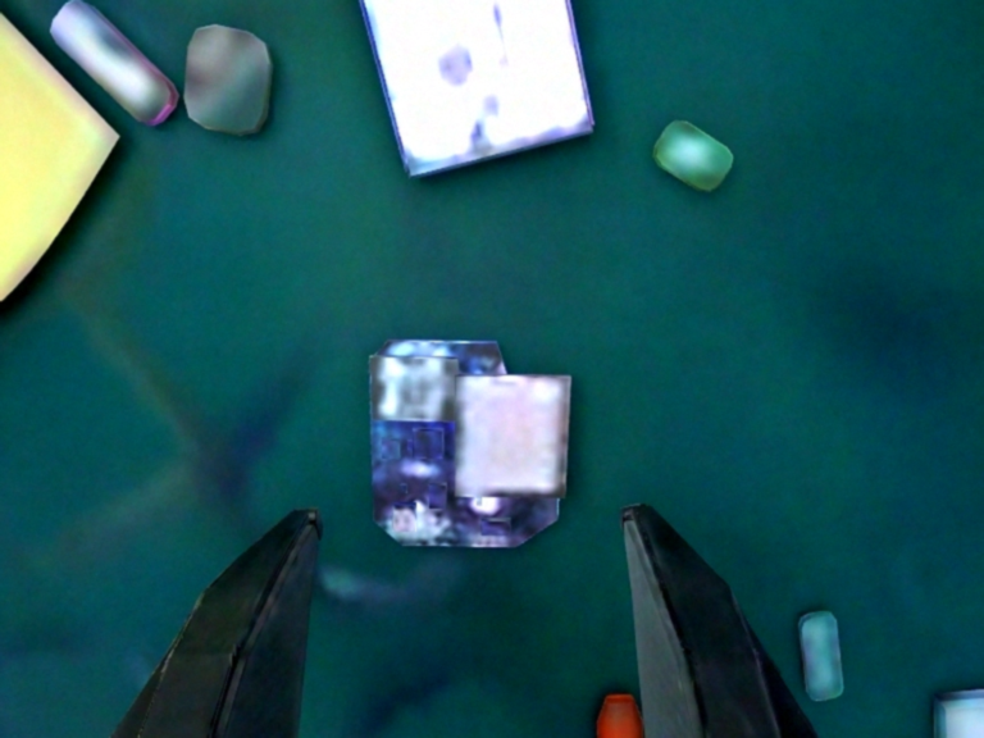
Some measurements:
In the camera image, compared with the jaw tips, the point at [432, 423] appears higher.
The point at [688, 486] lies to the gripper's right.
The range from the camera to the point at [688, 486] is 5 in.
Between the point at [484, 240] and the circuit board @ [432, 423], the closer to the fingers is the circuit board @ [432, 423].
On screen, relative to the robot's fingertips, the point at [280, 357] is higher.
